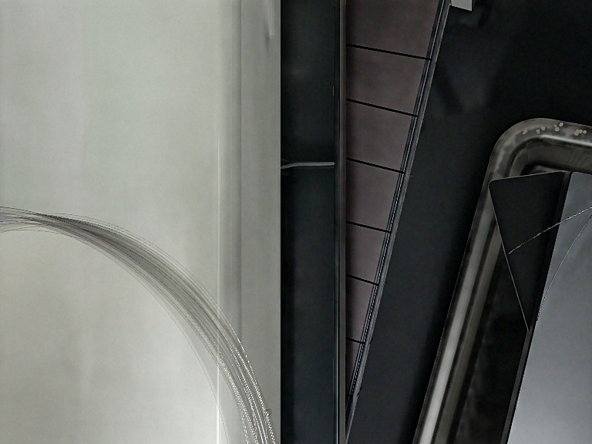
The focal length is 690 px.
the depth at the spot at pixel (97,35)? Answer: Roughly 5.3 in
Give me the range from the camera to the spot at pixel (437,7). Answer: Roughly 7.6 in
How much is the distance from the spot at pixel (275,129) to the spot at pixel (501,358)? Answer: Roughly 9.1 in
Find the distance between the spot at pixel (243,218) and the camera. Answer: Roughly 5.3 in
